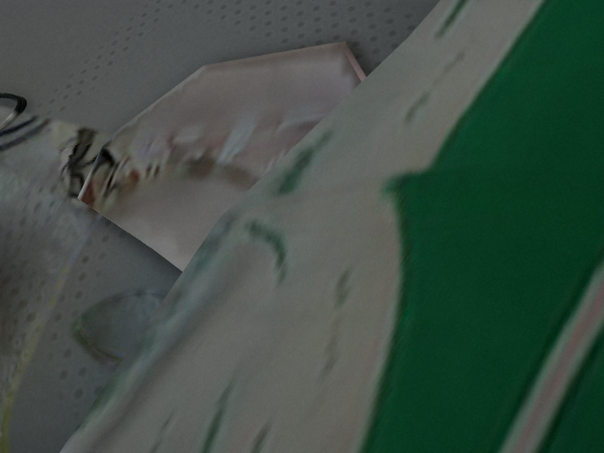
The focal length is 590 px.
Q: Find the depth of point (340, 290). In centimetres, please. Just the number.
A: 13.5
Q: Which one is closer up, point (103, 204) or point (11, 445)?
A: point (11, 445)
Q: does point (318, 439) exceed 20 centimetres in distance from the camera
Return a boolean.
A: False
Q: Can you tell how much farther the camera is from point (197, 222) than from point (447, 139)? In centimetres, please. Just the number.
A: 9.2
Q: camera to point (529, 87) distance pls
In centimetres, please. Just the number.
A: 15.0
